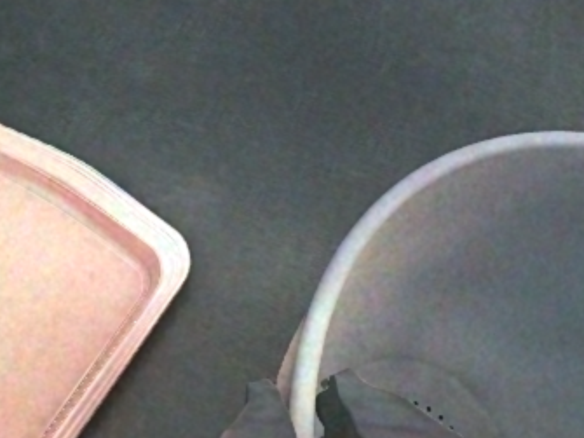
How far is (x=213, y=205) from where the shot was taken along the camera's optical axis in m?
0.222

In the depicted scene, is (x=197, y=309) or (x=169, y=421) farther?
(x=197, y=309)

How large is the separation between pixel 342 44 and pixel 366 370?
0.186 meters

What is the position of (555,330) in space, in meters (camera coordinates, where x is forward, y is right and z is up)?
(0.160, 0.082, -0.036)

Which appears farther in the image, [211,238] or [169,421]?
[211,238]

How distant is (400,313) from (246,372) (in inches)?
2.59

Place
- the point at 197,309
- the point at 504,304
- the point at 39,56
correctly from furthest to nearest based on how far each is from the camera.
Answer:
1. the point at 39,56
2. the point at 197,309
3. the point at 504,304

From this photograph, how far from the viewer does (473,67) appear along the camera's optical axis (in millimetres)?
284

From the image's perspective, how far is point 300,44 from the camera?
27.8cm

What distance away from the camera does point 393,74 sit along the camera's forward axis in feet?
0.902

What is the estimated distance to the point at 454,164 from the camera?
0.096m

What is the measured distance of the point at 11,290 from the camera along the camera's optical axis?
18.8 centimetres

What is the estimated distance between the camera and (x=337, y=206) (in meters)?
0.231

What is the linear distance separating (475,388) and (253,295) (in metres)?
0.092

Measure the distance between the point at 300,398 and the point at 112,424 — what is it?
135 mm

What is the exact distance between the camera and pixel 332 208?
0.230 m

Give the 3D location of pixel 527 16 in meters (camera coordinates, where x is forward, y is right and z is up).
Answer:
(0.309, 0.137, 0.120)

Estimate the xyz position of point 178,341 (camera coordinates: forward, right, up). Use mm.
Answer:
(190, -48, -51)

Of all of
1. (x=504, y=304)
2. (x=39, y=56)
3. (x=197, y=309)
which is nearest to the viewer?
(x=504, y=304)

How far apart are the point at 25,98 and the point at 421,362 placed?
231 mm

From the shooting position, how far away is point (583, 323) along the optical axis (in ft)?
0.500

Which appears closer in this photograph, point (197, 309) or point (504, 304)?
point (504, 304)

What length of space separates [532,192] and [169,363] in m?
0.141
